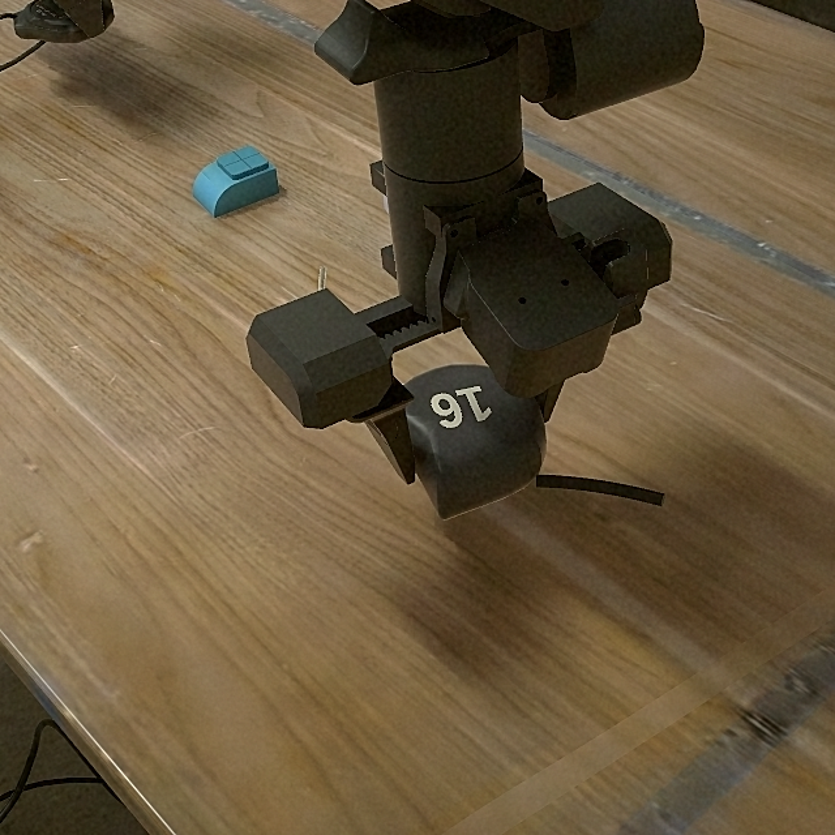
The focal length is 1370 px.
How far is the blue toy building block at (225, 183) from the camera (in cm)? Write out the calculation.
True size ≈ 5.7 cm
Endpoints: (193, 196), (272, 165)
Size in pixels = √((272 − 193)² + (196 − 165)²) = 85 px
Distance from the camera = focal length × true size / size in pixels = 1370 × 5.7 / 85 = 91.9 cm
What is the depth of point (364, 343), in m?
0.548
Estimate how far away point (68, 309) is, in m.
0.812
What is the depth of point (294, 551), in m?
0.659
